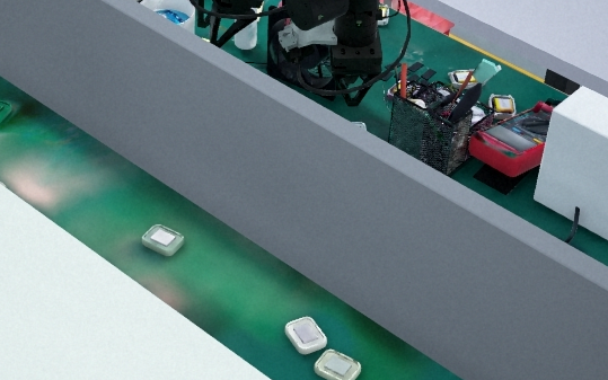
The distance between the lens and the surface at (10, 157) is 1.7 m.
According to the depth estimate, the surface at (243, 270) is 1.6 m from the camera.
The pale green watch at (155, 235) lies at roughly 1.6 m from the camera.
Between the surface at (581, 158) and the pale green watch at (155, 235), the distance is 0.5 m.
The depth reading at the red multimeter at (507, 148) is 1.7 m.
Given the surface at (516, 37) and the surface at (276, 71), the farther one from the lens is the surface at (276, 71).
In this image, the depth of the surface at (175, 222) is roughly 1.7 m.
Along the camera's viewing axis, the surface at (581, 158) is 1.6 m out.
